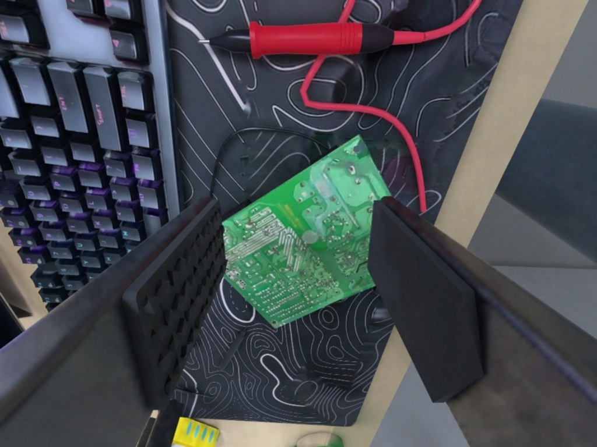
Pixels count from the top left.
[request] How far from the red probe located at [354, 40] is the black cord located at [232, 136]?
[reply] 10.3 cm.
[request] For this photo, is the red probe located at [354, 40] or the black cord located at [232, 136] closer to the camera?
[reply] The red probe.
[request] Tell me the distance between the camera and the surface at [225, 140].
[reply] 20.9 cm.
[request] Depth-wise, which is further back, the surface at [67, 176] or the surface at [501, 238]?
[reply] The surface at [501, 238].
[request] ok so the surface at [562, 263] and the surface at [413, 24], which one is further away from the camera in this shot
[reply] The surface at [562, 263].
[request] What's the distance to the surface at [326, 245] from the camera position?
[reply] 20.9 cm.
